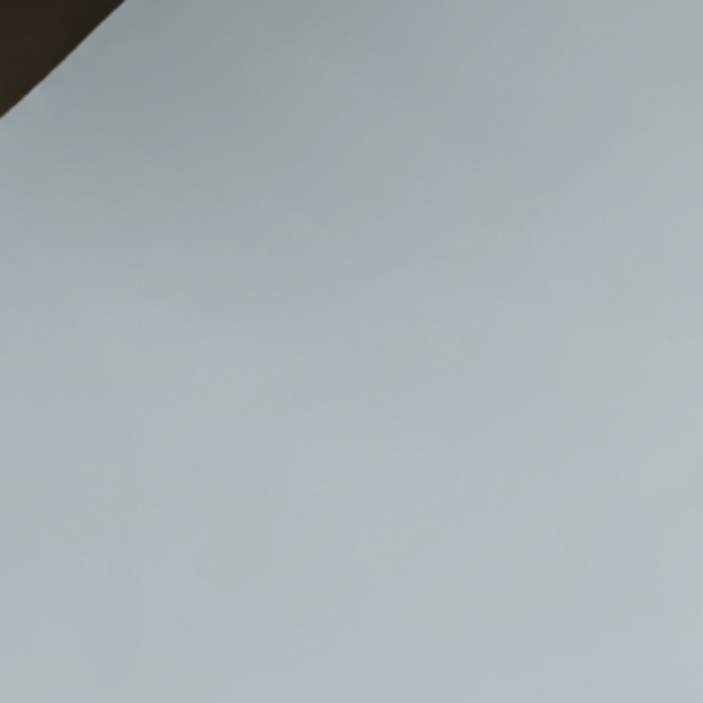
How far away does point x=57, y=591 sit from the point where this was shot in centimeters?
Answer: 90.1 cm.
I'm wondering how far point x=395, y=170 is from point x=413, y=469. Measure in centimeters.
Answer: 4.5 cm.
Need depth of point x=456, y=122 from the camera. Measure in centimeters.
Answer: 92.4 cm.
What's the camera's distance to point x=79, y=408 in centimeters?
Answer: 91.1 cm.
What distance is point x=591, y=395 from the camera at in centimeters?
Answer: 91.2 cm.
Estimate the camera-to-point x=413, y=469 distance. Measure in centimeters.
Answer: 90.8 cm.
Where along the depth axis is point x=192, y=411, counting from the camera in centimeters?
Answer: 91.3 cm.
